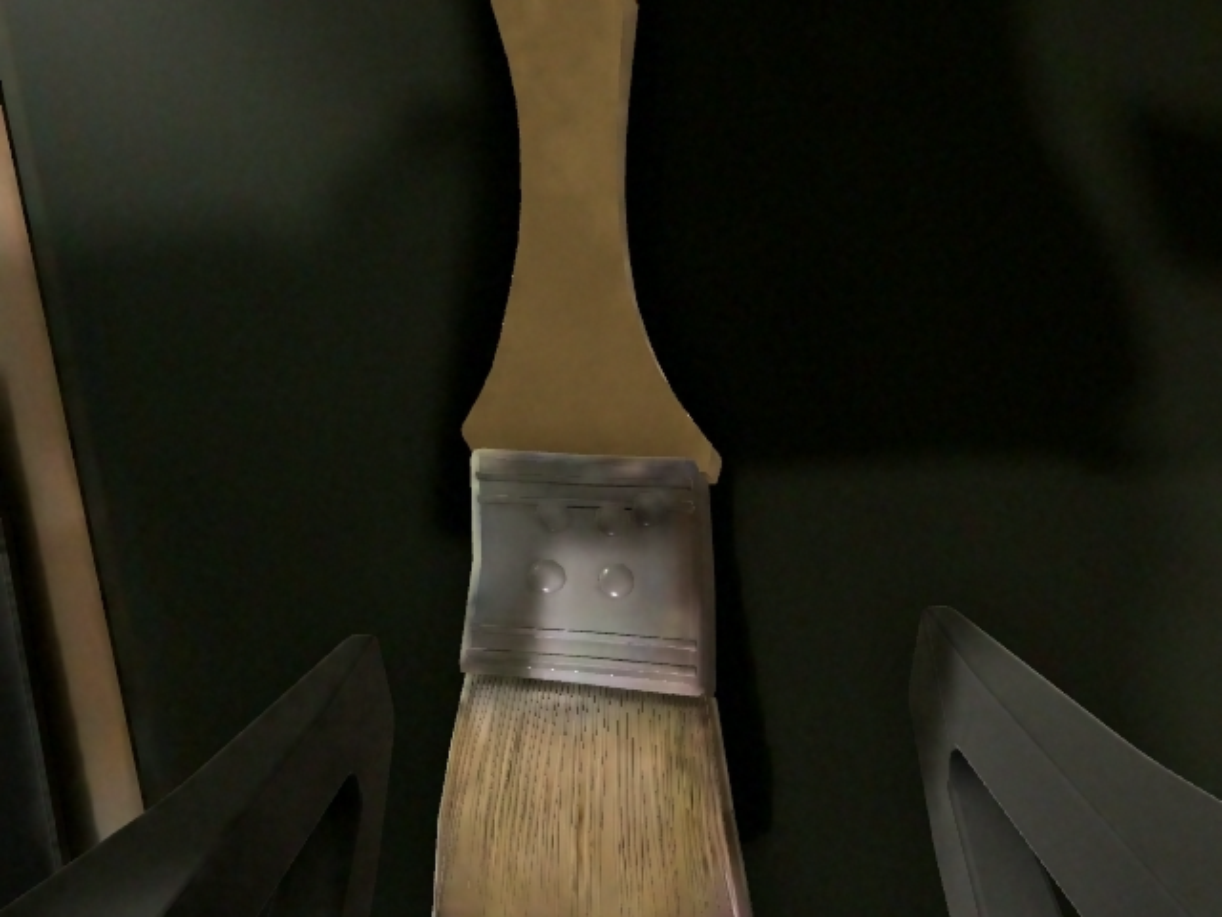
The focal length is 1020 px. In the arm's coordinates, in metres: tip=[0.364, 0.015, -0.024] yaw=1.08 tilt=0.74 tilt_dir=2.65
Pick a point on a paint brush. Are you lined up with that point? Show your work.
Paint brush: pixel (577, 440)
Spot straight below the gripper: (646, 657)
Offset right in the image ≈ -0.009 m
Offset up in the image ≈ 0.029 m
Image right, in the arm's axes = (cos(yaw), sin(yaw)) = (cos(1.08), sin(1.08)) = (0.471, 0.882)
Image up, in the arm's axes = (-sin(yaw), cos(yaw)) = (-0.882, 0.471)
Move = offset right × image right + offset up × image up = -0.009 × (0.471, 0.882) + 0.029 × (-0.882, 0.471) = (-0.030, 0.006) m
Goal = tip + move = (0.364, 0.015) + (-0.030, 0.006) = (0.334, 0.021) m
Length of the move = √((-0.030)² + 0.006²) = 0.031 m
Lined up (within 0.02 m)? 0.031 ≥ 0.02, so no
